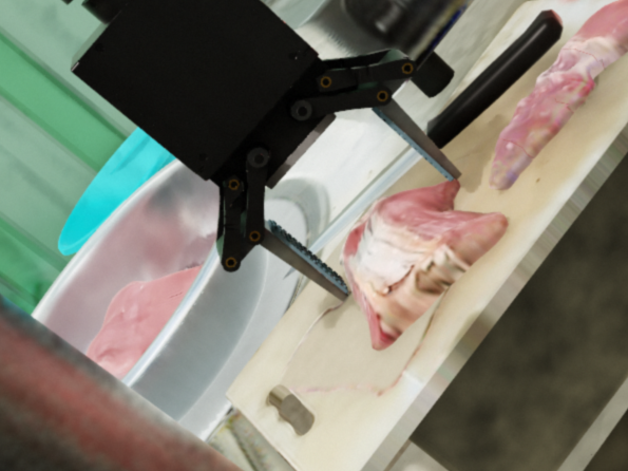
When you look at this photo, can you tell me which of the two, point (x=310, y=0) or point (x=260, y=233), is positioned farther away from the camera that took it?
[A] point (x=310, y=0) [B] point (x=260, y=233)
[A]

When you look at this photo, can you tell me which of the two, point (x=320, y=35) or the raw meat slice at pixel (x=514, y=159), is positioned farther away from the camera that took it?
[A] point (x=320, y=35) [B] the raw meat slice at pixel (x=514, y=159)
[A]

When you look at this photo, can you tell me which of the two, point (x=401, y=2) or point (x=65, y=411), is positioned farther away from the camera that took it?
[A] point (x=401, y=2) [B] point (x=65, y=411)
[A]

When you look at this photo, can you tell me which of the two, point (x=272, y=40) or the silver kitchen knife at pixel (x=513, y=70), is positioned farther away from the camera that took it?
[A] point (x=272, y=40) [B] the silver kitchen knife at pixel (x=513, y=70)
[B]

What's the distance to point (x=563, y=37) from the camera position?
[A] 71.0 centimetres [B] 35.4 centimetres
[A]

